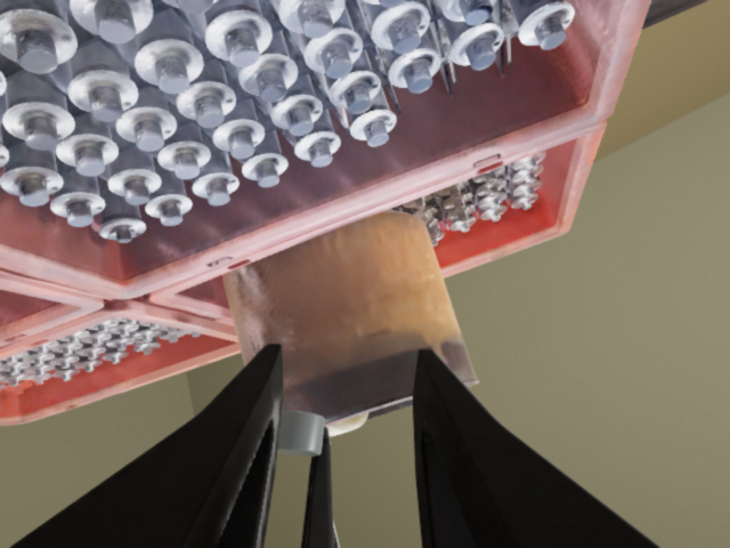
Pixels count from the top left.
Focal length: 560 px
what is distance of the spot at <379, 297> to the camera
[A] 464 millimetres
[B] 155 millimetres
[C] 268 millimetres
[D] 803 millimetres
A
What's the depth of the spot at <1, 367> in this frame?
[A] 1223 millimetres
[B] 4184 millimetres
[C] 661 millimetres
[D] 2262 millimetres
C
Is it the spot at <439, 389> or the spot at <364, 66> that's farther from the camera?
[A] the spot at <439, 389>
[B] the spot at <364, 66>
B
